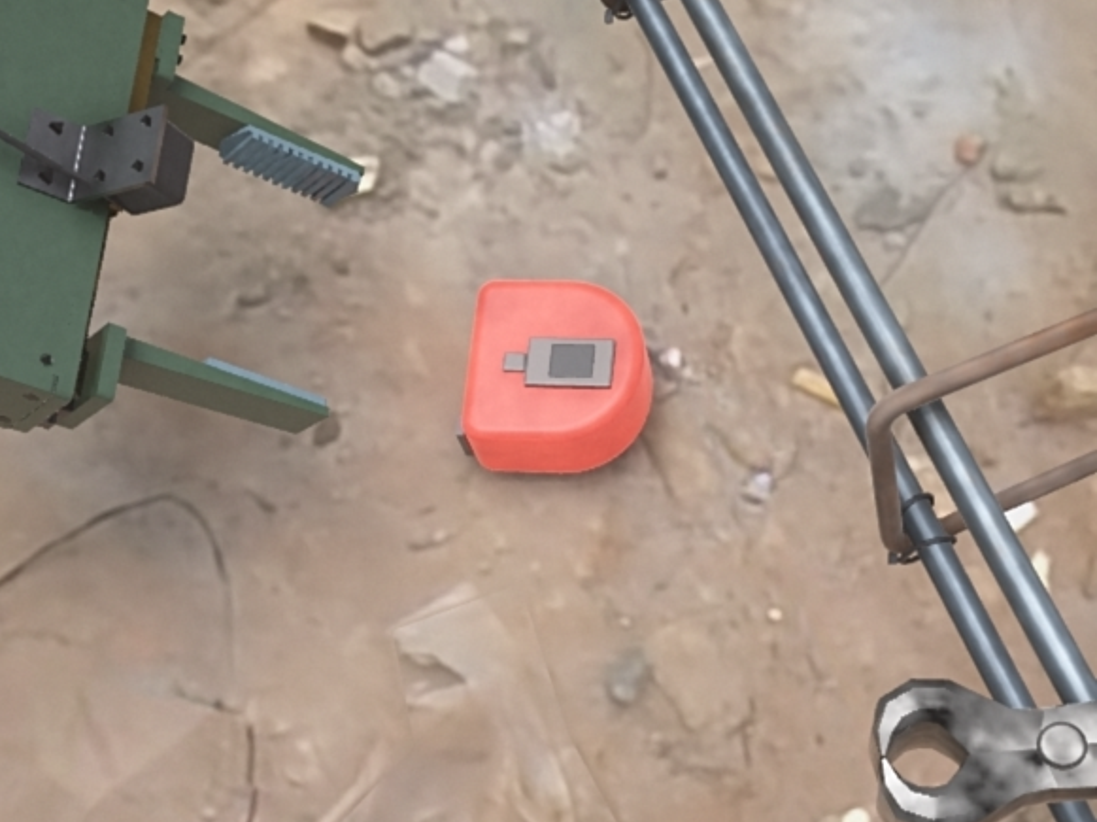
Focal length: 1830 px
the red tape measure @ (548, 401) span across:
6.8 centimeters
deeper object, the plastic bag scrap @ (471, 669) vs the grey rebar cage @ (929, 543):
the plastic bag scrap
